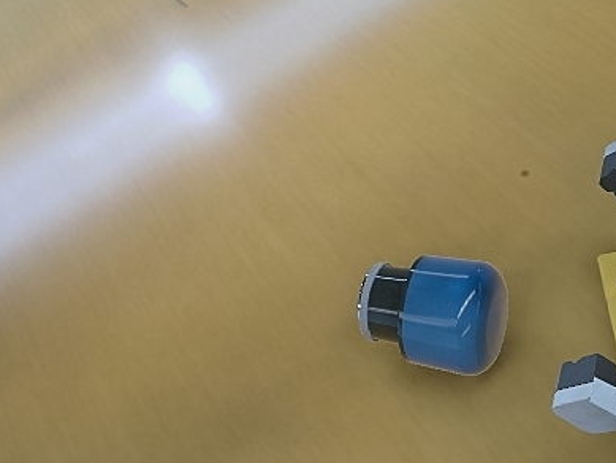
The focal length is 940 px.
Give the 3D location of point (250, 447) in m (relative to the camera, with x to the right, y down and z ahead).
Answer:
(-0.023, 0.087, 0.381)

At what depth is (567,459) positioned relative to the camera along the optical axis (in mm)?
343

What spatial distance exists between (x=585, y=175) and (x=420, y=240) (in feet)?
0.252

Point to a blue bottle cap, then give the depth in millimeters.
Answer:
(453, 313), 344 millimeters

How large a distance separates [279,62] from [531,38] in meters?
0.136

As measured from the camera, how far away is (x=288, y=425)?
15.06 inches

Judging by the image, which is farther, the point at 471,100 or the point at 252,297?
the point at 471,100

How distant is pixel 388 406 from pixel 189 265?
0.416ft

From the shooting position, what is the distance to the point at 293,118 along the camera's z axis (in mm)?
490

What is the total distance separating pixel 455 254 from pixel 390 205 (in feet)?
0.141

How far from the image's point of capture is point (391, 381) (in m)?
0.382

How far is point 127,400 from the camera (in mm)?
412

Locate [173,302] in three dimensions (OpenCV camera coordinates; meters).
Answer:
(-0.063, 0.033, 0.438)

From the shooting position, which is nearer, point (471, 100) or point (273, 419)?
point (273, 419)

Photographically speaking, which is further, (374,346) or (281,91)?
(281,91)

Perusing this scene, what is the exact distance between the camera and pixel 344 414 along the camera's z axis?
14.90 inches

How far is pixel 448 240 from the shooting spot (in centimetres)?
41.5

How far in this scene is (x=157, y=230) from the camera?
0.469 meters
